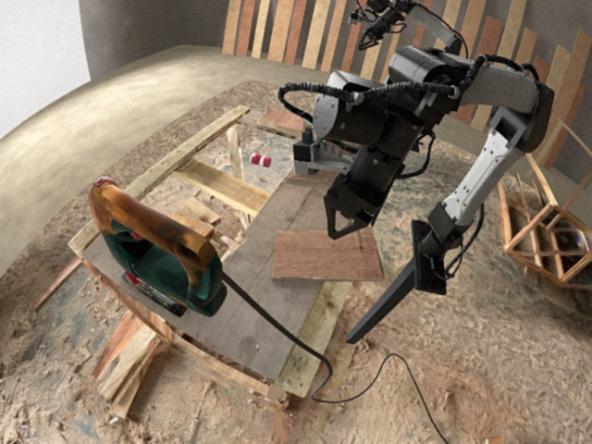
Operator: Need the closer of the brown wooden plank at [348, 263] and the black power cord at [244, 297] to the camera. Answer in a sentence.
Robot: That would be the black power cord.
Operator: Between the spot at pixel [268, 222] and the spot at pixel [554, 205], how much farther out is the latter? Answer in a sentence.
Robot: The spot at pixel [554, 205] is 63.7 cm farther back.
Operator: Which of these is closer to the viewer: the spot at pixel [191, 141] or the spot at pixel [96, 239]? Tell me briefly.
Robot: The spot at pixel [96, 239].
Operator: Which is closest to the camera between the spot at pixel [240, 304] and the spot at pixel [227, 197]? Answer in a sentence.
Robot: I'd say the spot at pixel [240, 304].
Operator: Please tell me the depth of the spot at pixel [353, 152] as seen from the camera. Tell me briefly.
Robot: Looks like 36.8 cm.
Operator: Calculate the distance from the spot at pixel [353, 152] to the black power cord at [244, 297]. Tell me briefly.
Robot: Estimated: 24.6 cm.
